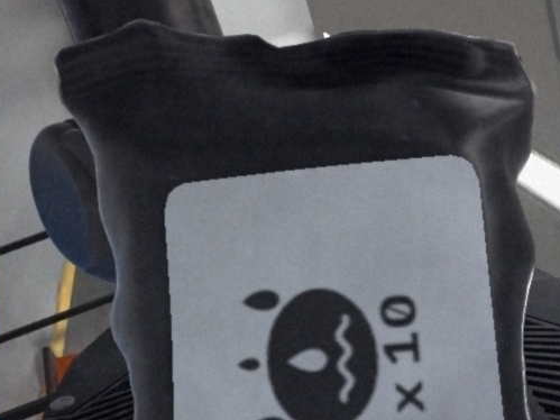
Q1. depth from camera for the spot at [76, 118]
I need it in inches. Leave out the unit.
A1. 6.3

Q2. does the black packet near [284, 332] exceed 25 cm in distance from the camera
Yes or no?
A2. no

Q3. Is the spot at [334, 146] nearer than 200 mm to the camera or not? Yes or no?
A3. yes

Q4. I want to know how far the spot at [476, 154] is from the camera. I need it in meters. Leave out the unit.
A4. 0.139

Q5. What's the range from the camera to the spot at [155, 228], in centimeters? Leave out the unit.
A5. 14.7

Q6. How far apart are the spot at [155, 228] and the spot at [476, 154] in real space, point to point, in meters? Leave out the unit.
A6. 0.057

